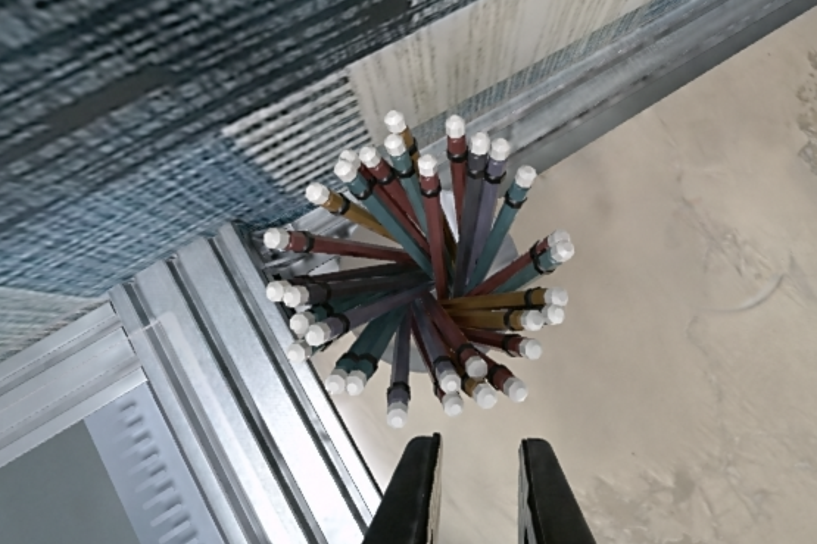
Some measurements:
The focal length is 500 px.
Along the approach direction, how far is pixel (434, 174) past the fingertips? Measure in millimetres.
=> roughly 107 millimetres
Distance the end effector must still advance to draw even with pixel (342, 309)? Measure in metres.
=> roughly 0.089 metres
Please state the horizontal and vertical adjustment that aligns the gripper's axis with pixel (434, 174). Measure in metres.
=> 0.016 metres to the left, then 0.013 metres up
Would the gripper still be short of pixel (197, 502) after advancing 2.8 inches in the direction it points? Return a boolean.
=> true
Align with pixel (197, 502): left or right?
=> left
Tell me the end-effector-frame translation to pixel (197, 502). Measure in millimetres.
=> 169 millimetres to the left, then 209 millimetres down, then 116 millimetres forward
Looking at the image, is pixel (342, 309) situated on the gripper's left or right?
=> left
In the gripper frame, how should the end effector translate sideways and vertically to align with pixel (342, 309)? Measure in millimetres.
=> 52 millimetres to the left, then 36 millimetres down
